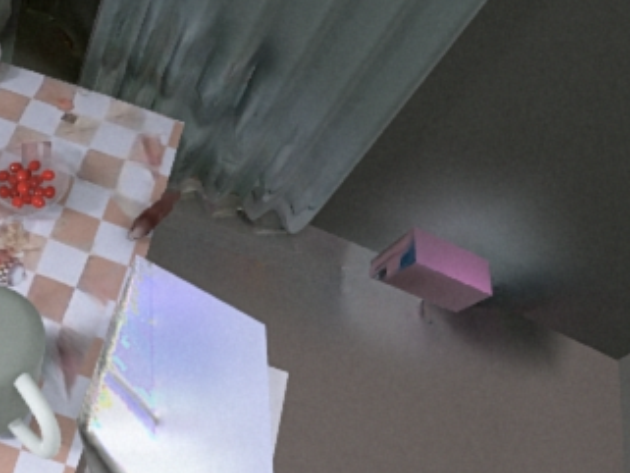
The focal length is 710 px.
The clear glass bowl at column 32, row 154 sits 1.10 meters from the camera.
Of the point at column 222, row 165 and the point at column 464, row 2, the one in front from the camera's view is the point at column 464, row 2.
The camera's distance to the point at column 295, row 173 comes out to 1.90 meters.
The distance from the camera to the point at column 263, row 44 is 1.59 meters.
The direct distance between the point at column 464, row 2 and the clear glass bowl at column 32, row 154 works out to 0.88 meters.
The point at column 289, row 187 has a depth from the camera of 1.96 meters.
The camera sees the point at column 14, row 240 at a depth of 1.04 meters.
